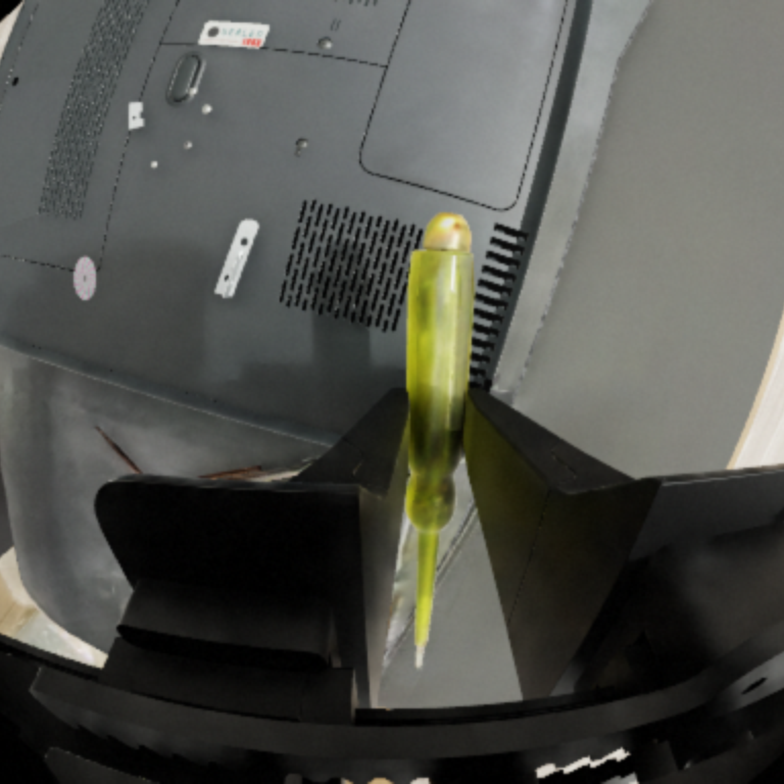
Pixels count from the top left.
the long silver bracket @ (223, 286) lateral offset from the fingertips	Left: 64 mm
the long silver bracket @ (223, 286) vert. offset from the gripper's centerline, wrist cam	Up: 23 mm
